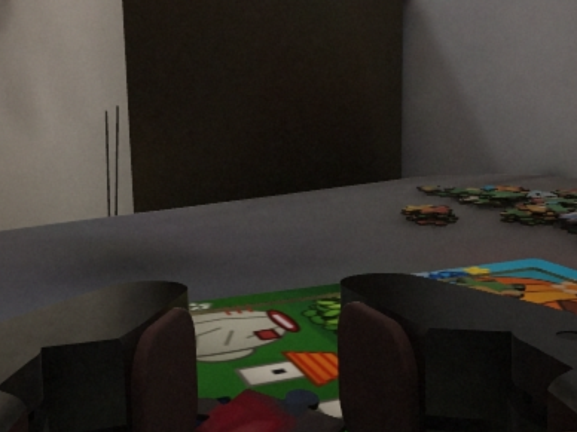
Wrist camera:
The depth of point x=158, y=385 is 12.1 cm.
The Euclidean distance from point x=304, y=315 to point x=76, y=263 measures 16.4 cm.
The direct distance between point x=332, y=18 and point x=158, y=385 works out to 72.2 cm.
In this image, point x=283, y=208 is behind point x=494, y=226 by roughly 7.9 cm.
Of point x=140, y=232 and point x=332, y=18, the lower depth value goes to point x=140, y=232.
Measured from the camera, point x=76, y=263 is 38.4 cm away.
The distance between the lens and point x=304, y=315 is 28.7 cm.
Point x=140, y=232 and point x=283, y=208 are 13.1 cm apart.
